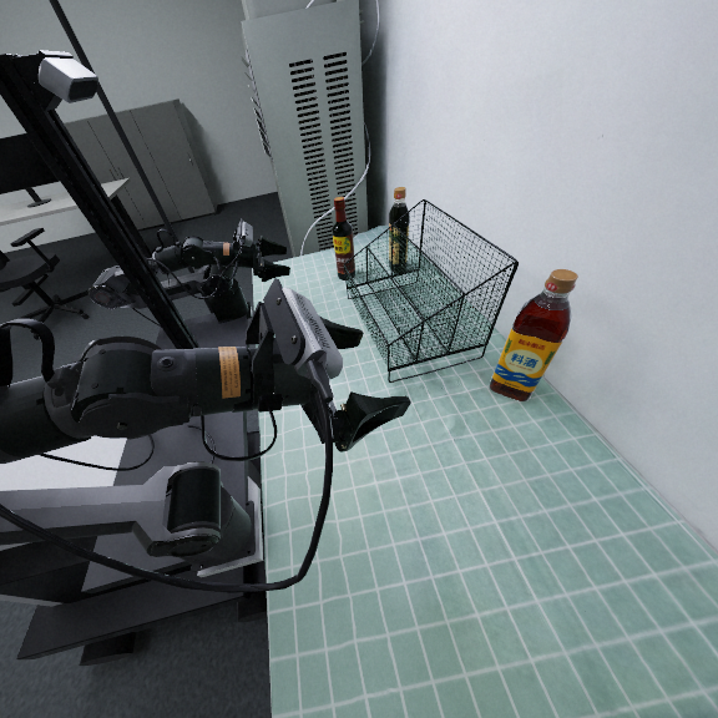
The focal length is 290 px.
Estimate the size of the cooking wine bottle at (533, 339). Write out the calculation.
Real size ≈ 25.3 cm
Opposite edges: (505, 396), (568, 270)
Size in the image = √((568 - 505)² + (396 - 270)²) = 141 px
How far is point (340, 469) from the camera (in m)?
0.54
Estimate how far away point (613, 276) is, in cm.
43.1
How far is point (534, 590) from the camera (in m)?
0.39
